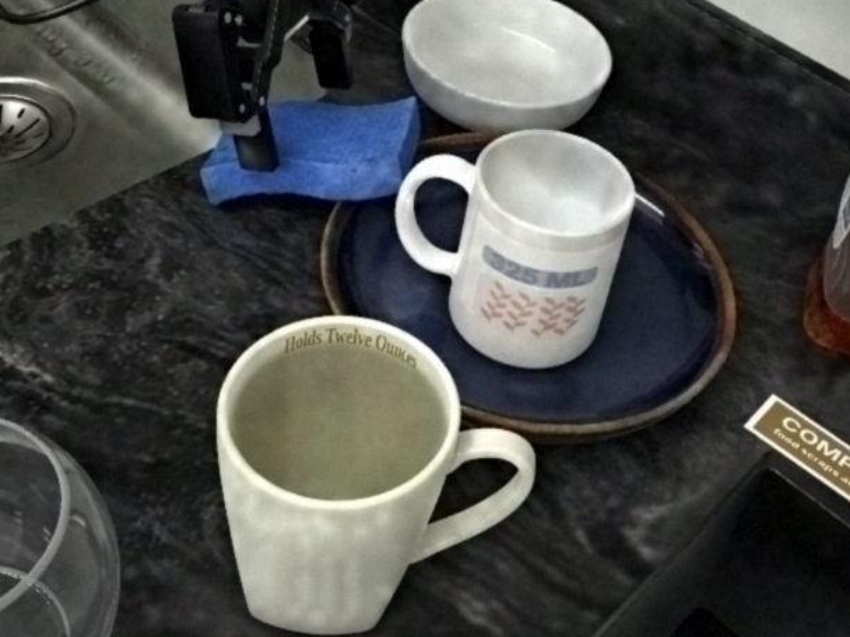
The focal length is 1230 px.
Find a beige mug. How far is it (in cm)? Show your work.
Position in the image: (340, 389)
Opposite edges: (234, 550), (449, 373)
Span in pixels = √((449 - 234)² + (550 - 373)²) = 278 px
Physical span ≈ 10.6 cm
Distance from the camera = focal length · physical span / span in pixels = 1230 · 10.6 / 278 = 46.9 cm
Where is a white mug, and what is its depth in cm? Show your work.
Position in the image: (548, 260)
Opposite edges: (395, 207), (614, 271)
Span in pixels = √((614 - 395)² + (271 - 207)²) = 228 px
Physical span ≈ 11.9 cm
Distance from the camera = focal length · physical span / span in pixels = 1230 · 11.9 / 228 = 64.2 cm
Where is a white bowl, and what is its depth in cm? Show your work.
Position in the image: (469, 67)
Opposite edges: (404, 59), (611, 59)
Span in pixels = 611 - 404 = 207 px
Physical span ≈ 13.8 cm
Distance from the camera = focal length · physical span / span in pixels = 1230 · 13.8 / 207 = 82.0 cm
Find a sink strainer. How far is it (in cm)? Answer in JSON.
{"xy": [9, 119], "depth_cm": 98.9}
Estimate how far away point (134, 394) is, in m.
0.596
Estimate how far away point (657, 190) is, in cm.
73.9
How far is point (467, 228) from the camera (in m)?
0.616
